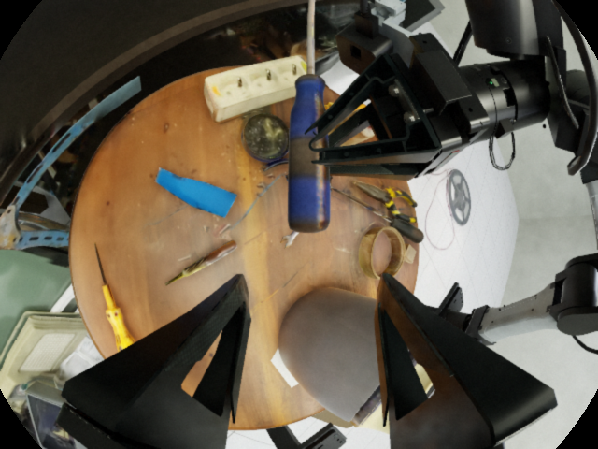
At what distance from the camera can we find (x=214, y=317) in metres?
0.07

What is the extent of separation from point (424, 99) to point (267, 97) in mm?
238

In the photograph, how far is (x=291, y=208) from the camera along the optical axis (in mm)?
137

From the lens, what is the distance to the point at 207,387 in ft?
0.23

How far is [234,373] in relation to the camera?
7.5cm

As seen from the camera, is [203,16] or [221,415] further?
[203,16]

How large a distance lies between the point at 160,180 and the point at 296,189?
19.6 centimetres

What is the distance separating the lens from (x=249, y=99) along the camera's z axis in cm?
26.3

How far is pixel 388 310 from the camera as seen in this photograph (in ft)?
0.25

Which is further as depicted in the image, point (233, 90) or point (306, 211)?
point (233, 90)

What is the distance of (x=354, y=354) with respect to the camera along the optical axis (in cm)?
19.6

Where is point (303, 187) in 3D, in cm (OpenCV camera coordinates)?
(0.2, -2.1, 13.4)

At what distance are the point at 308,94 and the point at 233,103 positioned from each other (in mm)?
154

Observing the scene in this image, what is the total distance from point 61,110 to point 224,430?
13.43 inches

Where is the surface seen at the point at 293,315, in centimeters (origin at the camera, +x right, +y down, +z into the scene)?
(-0.7, 11.8, 29.0)

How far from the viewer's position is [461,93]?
81mm

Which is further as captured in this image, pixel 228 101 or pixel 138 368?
pixel 228 101

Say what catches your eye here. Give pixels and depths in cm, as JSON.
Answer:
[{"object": "blue strip", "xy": [216, 200], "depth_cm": 27.1}, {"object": "shallow round container", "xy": [269, 145], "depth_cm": 30.0}, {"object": "small yellow screwdriver", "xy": [122, 333], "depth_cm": 20.2}, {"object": "cream power strip", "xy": [273, 87], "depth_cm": 27.3}, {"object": "blue handled screwdriver", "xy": [303, 200], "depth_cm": 13.4}, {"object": "brown tape roll", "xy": [366, 253], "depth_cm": 35.1}]
